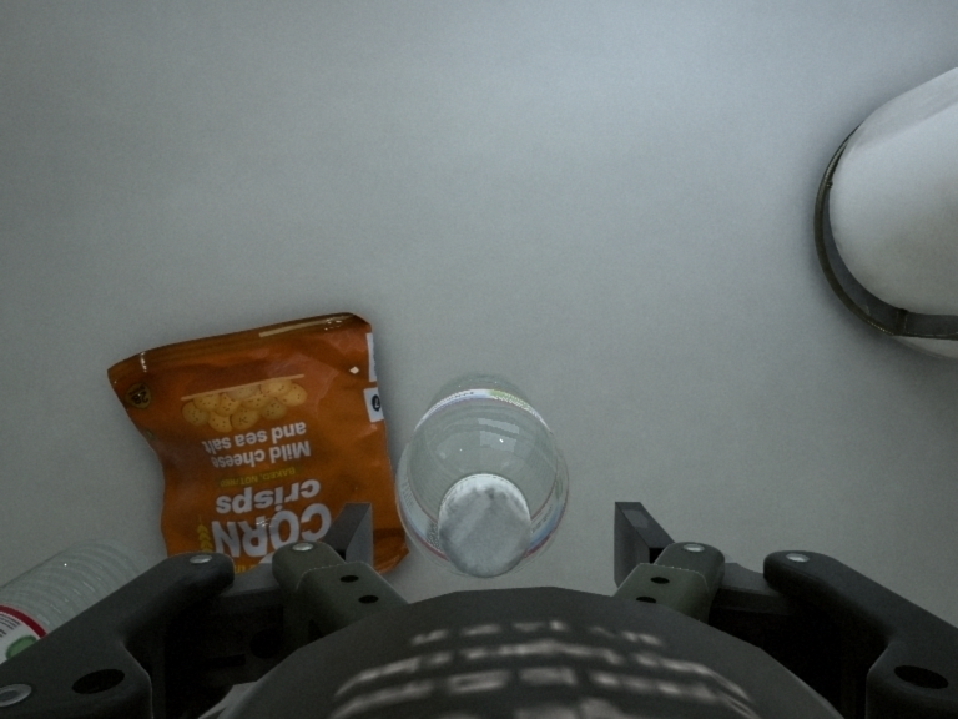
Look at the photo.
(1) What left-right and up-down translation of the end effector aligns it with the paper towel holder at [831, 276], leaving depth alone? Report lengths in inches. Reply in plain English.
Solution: Translate 7.4 inches to the right and 3.2 inches up.
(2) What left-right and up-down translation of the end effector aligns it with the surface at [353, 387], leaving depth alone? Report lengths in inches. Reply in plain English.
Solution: Translate 2.8 inches to the left and 0.9 inches up.
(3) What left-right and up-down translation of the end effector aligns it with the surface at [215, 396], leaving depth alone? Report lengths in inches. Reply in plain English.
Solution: Translate 5.6 inches to the left and 0.7 inches up.
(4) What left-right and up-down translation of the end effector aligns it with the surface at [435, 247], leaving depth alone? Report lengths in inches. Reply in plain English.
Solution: Translate 1.1 inches to the left and 3.9 inches up.
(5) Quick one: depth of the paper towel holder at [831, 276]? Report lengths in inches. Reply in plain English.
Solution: It's 14.9 inches away.
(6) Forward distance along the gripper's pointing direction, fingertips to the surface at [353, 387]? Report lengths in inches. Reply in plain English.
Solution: 7.5 inches in the pointing direction.
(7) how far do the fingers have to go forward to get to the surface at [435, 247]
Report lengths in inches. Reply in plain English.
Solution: Something like 8.2 inches.
